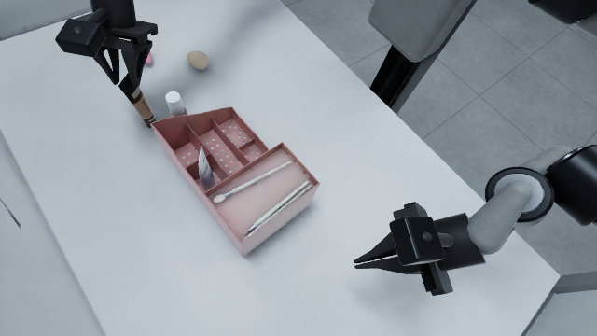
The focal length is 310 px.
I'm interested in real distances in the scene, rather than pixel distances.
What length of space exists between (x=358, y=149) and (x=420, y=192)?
0.159 m

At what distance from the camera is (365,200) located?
2.077 ft

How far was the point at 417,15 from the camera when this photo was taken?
24.27 inches

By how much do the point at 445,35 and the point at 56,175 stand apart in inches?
32.23

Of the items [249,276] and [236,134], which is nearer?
[249,276]

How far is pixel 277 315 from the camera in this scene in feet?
1.697

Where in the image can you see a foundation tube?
(138,95)

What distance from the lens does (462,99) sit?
1828mm

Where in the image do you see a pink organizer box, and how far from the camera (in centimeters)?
[245,203], 49.8 centimeters

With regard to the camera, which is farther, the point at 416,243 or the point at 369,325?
the point at 369,325

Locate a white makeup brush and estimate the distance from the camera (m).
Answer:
(218, 197), 0.488 m

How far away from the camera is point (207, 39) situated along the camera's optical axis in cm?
76.7

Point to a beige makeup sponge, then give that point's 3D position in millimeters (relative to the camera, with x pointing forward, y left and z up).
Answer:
[193,57], at (690, 235, 248)

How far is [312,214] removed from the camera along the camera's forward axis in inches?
23.77

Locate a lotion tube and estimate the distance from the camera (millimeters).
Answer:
(207, 177), 514 millimeters

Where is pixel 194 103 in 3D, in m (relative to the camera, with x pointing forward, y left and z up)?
(0.679, 0.229, 0.143)

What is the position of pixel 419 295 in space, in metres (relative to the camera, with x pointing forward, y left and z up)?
(0.564, -0.221, -0.233)

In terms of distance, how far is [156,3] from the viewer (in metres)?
0.798

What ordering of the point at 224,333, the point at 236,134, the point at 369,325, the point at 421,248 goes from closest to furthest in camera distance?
the point at 421,248 < the point at 224,333 < the point at 369,325 < the point at 236,134

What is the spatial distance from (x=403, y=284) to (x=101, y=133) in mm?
655

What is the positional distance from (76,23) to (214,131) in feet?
0.977

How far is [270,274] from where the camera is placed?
21.41 inches
